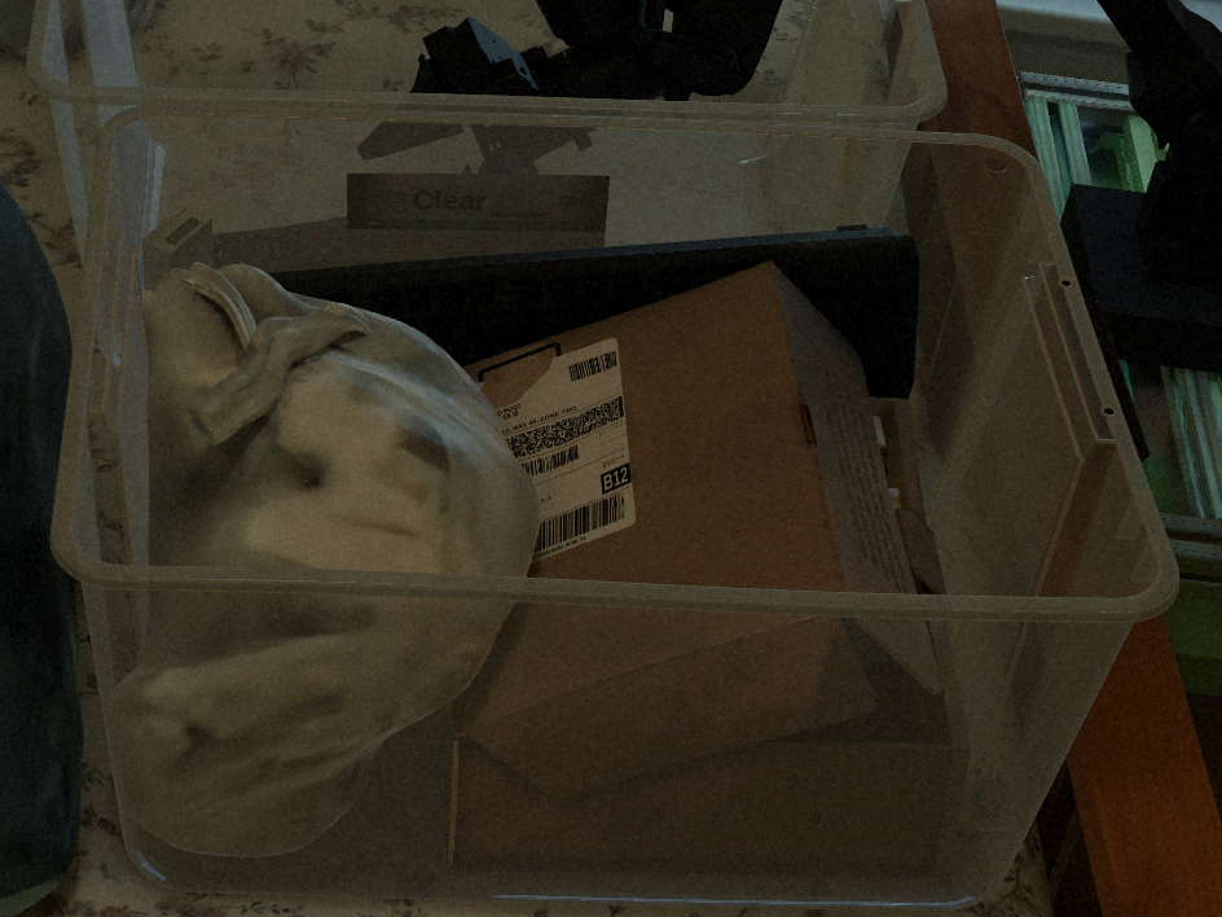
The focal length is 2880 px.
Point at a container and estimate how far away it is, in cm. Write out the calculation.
Pixel: (633, 746)
Opposite edges: (54, 495), (1163, 526)
Span in the image = sqrt((1163 - 54)^2 + (526 - 495)^2) = 1109 px
Physical span: about 55.1 cm
Distance = focal length * physical span / span in the image = 2880 * 55.1 / 1109 = 143.1 cm
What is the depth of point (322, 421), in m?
1.499
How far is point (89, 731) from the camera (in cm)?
159.6
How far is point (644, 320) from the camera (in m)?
1.681
